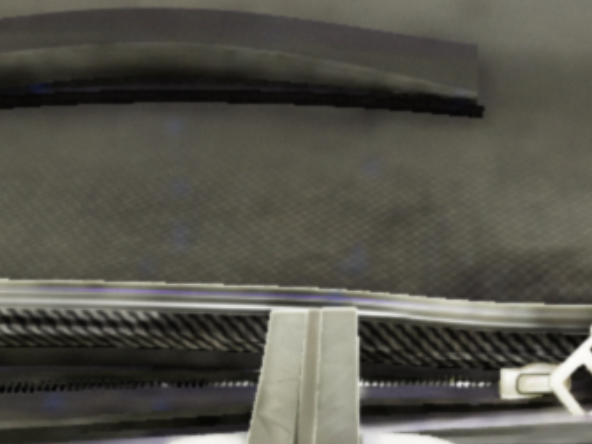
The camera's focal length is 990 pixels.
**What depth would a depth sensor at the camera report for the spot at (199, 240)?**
16.7 cm.

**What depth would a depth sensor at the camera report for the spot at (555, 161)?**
19.3 cm.

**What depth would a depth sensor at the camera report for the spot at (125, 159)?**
19.1 cm.

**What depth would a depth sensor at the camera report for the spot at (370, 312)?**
14.8 cm.

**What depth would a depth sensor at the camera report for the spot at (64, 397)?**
15.4 cm.

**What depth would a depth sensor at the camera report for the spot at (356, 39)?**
22.4 cm.

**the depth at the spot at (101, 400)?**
15.2 cm.

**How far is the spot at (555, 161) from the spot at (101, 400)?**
9.9 cm.

